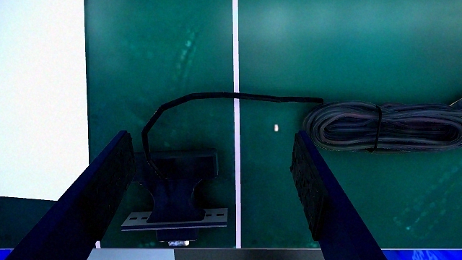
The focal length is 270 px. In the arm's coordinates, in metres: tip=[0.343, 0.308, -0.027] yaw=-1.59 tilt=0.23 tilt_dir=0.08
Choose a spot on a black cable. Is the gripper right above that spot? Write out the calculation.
Black cable: pixel (222, 94)
Where the gripper would land: (220, 124)
Gap right in the picture ≈ 0.004 m
Gap up in the picture ≈ 0.028 m
Picture right, in the arm's axes = (cos(yaw), sin(yaw)) = (cos(-1.59), sin(-1.59)) = (-0.019, -1.000)
Picture up, in the arm's axes = (-sin(yaw), cos(yaw)) = (1.000, -0.019)
Move = gap right × picture right + gap up × picture up = 0.004 × (-0.019, -1.000) + 0.028 × (1.000, -0.019) = (0.028, -0.005) m
New position = tip + move = (0.343, 0.308) + (0.028, -0.005) = (0.371, 0.303) m
Distance to move = √(0.028² + (-0.005)²) = 0.028 m
Lined up (within 0.02 m)? 0.028 ≥ 0.02, so no
